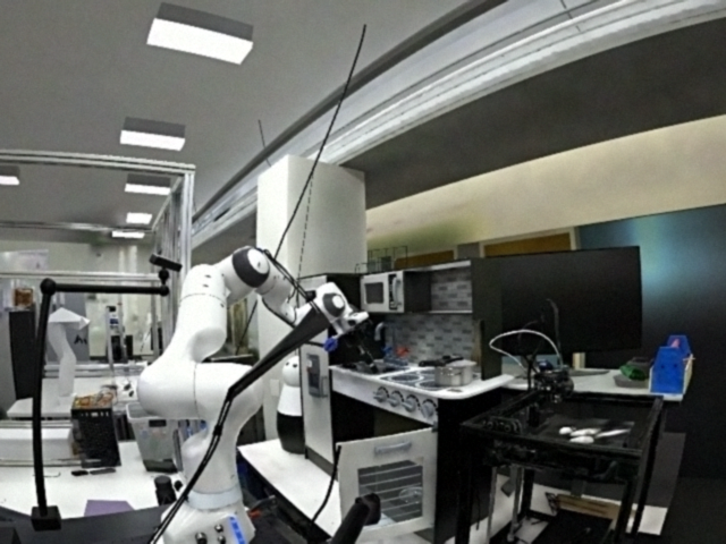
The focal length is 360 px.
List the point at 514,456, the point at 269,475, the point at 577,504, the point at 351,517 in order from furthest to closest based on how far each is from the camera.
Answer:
the point at 269,475 → the point at 577,504 → the point at 514,456 → the point at 351,517

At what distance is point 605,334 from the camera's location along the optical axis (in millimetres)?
1119

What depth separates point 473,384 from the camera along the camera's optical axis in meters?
0.979

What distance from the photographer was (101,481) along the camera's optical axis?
129.0 centimetres

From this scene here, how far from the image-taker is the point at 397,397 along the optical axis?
105.8cm

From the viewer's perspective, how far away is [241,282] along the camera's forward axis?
32.21 inches

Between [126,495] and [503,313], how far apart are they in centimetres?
184.7

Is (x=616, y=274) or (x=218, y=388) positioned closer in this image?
(x=218, y=388)

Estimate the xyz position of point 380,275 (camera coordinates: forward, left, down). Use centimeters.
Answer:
(139.8, -6.7, 1.5)

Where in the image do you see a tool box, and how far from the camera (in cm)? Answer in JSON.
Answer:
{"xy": [669, 375], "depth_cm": 70.9}

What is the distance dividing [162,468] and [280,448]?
667 mm

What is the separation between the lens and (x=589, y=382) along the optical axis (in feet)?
3.217

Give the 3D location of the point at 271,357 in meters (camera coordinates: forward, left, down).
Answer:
(0.625, 0.163, 0.153)

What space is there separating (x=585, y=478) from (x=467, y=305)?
74.0cm

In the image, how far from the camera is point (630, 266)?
107.8cm

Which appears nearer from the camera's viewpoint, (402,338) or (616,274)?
(616,274)

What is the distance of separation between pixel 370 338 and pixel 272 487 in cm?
78.1

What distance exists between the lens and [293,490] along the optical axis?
1288 mm
